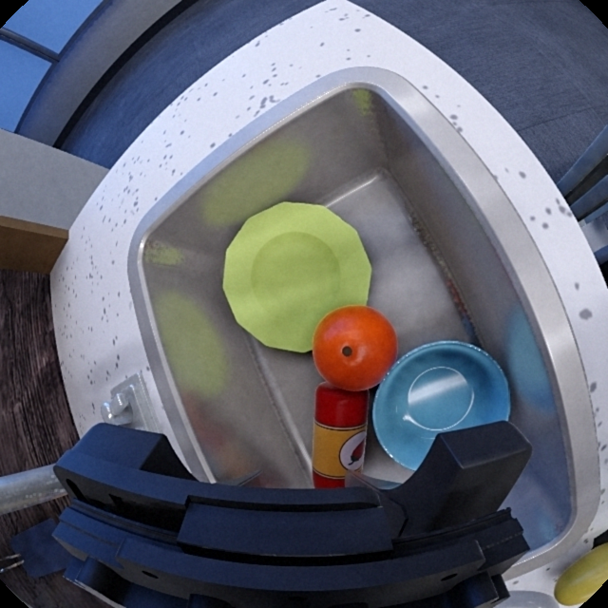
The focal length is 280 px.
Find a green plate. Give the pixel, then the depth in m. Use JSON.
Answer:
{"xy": [311, 271], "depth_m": 0.185}

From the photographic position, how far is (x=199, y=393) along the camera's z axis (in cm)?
14.7

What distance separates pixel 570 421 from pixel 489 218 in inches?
3.25

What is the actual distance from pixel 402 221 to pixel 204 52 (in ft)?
5.287

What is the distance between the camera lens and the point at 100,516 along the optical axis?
0.031 m

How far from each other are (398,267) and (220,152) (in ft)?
0.413

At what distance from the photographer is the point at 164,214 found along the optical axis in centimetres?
14.3

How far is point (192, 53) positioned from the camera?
40.98 inches

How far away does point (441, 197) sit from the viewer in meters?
0.110

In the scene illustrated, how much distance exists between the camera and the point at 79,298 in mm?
192

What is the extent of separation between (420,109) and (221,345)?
0.575 ft

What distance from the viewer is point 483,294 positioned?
0.116 metres

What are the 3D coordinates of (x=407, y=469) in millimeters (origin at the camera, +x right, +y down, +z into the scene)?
(71, 114, 162)

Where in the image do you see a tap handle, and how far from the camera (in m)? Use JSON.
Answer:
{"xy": [110, 413], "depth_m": 0.130}

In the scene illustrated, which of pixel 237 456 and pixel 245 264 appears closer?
pixel 237 456

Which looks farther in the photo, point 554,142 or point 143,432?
point 554,142

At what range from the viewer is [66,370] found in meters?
0.205

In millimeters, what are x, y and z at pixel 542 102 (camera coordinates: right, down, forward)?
(700, -592, 459)
